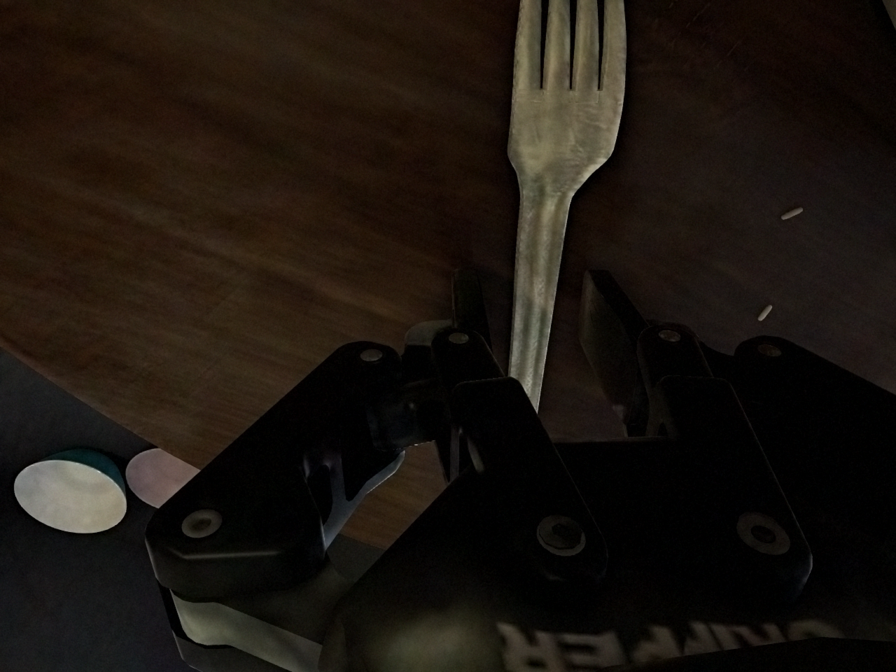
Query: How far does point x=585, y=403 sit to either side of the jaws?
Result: Right by 2.5 cm
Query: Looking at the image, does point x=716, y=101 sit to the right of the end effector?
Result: Yes
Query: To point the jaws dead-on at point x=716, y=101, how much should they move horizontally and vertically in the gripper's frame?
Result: Right by 4.6 cm, up by 5.2 cm
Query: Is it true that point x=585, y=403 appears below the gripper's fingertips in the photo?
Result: Yes
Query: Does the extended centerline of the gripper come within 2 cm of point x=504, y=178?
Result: No
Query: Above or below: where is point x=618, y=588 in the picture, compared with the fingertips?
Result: Below
